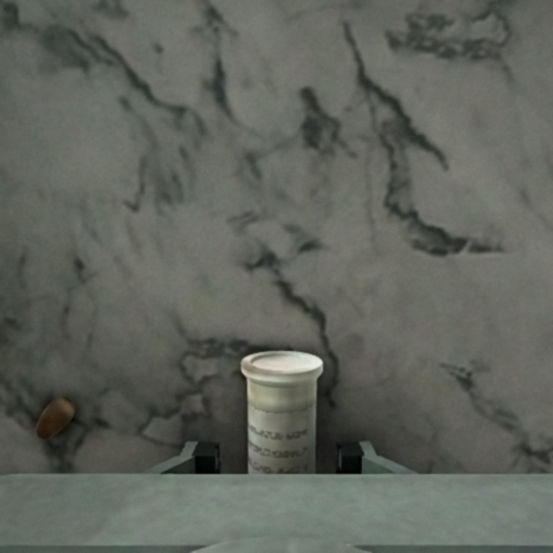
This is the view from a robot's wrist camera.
Question: Calculate the distance from the almond located at (57, 407) to the point at (123, 334).
Answer: 43mm

Question: Where along the depth axis is the point at (18, 122), counting from the camera?
Answer: 199mm

Question: I'd like the distance from the camera to the almond located at (57, 407).
Answer: 199mm

Question: What's the range from the camera to the point at (123, 334)?
Answer: 204mm

